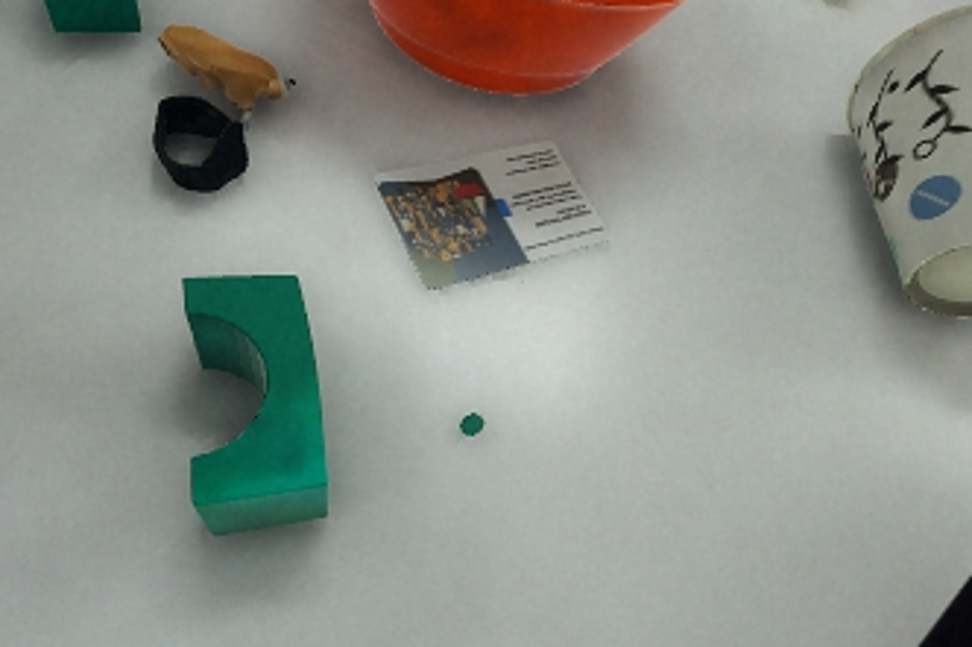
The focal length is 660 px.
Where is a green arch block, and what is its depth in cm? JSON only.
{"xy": [262, 464], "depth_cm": 15.6}
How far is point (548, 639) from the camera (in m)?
0.18
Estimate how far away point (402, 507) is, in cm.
19.1
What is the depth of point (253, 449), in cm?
15.7
